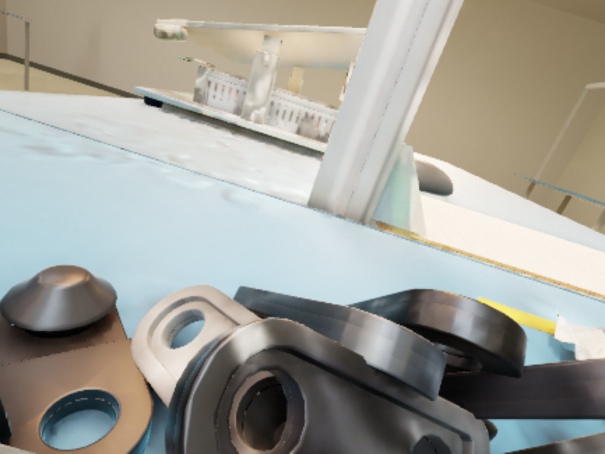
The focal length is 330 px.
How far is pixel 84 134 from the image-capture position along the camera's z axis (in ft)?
0.672

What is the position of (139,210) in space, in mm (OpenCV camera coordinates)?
(-66, -7, 131)

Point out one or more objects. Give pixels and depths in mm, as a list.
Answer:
- machine (257,41): 427 mm
- grey post (397,18): 168 mm
- paper sheet (503,240): 266 mm

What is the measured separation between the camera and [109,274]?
0.294 ft

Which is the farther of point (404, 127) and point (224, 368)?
point (404, 127)

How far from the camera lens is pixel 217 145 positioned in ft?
0.965

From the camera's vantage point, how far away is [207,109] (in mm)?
385

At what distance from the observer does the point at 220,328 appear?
6.3 cm

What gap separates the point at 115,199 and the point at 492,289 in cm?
18.1

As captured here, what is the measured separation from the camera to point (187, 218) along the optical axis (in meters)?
0.137

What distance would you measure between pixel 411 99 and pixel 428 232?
3.43 inches

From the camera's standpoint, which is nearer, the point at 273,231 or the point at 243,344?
the point at 243,344

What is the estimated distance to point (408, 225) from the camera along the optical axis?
0.208 metres

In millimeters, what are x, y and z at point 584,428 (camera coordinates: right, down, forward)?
(77, 55, 90)

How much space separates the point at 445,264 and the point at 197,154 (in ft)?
0.607

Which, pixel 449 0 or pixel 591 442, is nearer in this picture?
pixel 591 442

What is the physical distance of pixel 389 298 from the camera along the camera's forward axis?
5.8 cm

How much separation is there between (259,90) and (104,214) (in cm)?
31.2
